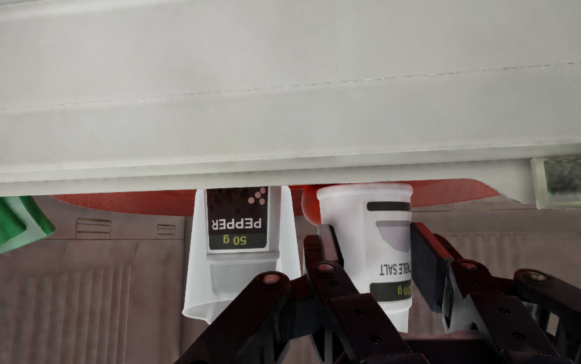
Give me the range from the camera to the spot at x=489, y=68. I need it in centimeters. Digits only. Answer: 7.1
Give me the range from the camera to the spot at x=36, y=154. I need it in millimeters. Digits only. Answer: 85
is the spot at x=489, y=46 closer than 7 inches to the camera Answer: Yep.
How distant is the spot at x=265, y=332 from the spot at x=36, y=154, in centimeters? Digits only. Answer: 7.2
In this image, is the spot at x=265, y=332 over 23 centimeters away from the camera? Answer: Nope.
